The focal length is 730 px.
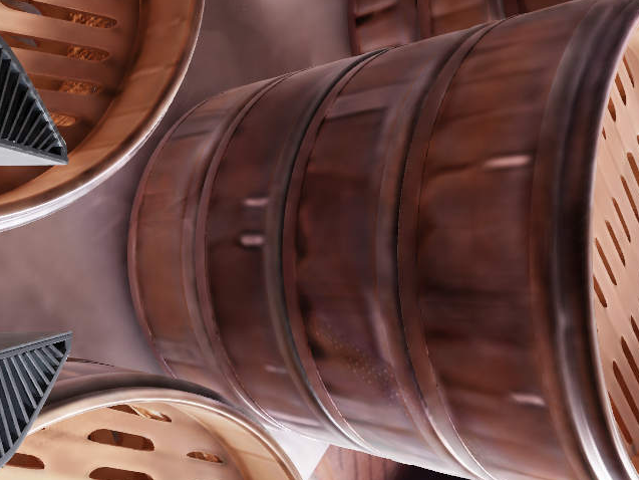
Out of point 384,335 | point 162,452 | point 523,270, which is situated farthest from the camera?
point 162,452

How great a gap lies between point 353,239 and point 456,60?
79mm

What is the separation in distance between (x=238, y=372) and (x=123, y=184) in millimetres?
123

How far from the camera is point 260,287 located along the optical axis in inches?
12.55

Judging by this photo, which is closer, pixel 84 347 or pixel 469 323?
pixel 469 323

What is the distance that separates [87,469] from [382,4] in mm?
358

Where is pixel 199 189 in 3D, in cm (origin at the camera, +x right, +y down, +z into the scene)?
(-5.9, -2.5, 35.7)

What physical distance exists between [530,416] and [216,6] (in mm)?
311

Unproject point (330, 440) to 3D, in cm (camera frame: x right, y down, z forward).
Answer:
(0.5, 9.9, 36.1)

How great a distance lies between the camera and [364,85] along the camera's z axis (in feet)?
1.030

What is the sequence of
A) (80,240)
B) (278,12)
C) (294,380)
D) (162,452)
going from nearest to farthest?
1. (162,452)
2. (294,380)
3. (80,240)
4. (278,12)

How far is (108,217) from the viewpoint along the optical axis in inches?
15.32

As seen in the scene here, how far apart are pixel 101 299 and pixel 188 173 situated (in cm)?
8.3

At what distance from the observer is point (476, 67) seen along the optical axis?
272 millimetres

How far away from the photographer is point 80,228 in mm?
378

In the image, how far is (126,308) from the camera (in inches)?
15.58

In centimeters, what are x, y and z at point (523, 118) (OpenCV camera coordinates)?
(6.6, -3.9, 24.1)

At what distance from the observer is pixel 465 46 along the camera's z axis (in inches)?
11.45

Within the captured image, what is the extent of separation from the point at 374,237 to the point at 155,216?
149mm

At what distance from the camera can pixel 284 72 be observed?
1.581ft

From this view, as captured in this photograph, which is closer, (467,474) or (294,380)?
(467,474)

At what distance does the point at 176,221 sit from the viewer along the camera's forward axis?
1.196ft

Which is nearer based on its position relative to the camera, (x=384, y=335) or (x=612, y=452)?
(x=612, y=452)
